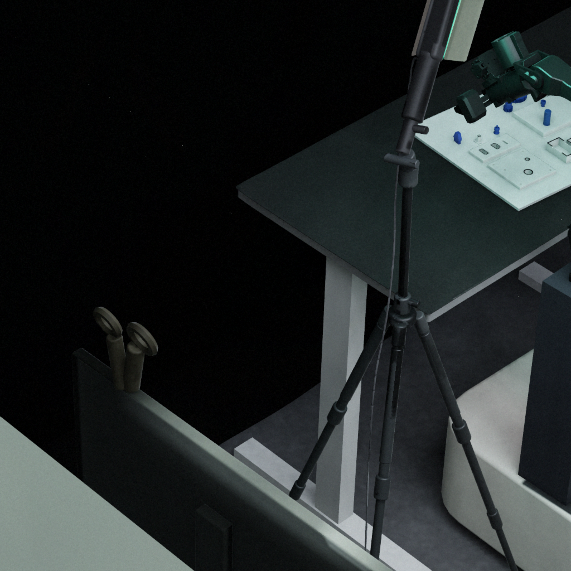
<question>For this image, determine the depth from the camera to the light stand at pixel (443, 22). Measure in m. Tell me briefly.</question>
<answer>I'd estimate 4.13 m.</answer>
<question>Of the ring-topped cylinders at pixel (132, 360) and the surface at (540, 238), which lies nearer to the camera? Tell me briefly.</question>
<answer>The ring-topped cylinders at pixel (132, 360) are closer.</answer>
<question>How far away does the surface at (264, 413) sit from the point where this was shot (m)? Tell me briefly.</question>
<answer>It's about 5.56 m away.</answer>
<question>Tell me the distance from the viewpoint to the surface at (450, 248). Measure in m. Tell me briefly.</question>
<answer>I'd estimate 4.71 m.</answer>
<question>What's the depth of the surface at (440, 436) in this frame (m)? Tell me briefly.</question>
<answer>5.52 m.</answer>
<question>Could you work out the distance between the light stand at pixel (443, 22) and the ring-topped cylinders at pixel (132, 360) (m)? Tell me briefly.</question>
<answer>About 0.97 m.</answer>
